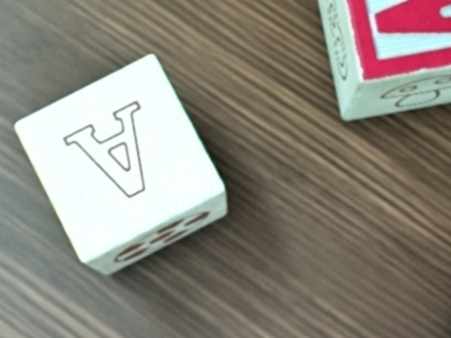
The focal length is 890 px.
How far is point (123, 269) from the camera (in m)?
0.194
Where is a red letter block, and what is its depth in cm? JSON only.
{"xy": [406, 6], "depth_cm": 16.8}
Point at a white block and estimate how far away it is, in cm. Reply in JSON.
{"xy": [111, 174], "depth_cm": 16.4}
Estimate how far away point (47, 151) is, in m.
0.165
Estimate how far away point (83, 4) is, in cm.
20.2
